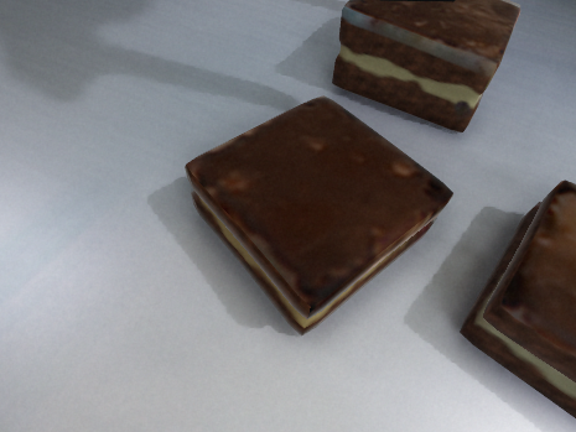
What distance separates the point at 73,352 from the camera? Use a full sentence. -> Judging by eye, the point at 73,352 is 10.1 centimetres from the camera.
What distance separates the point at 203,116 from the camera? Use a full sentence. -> Judging by eye, the point at 203,116 is 15.2 centimetres from the camera.
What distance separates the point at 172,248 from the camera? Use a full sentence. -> Judging by eye, the point at 172,248 is 11.9 centimetres from the camera.
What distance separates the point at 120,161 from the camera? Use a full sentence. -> Judging by eye, the point at 120,161 is 13.8 centimetres from the camera.
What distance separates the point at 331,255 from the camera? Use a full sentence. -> Judging by eye, the point at 331,255 is 9.4 centimetres from the camera.
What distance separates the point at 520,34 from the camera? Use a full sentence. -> Judging by eye, the point at 520,34 is 20.0 centimetres from the camera.
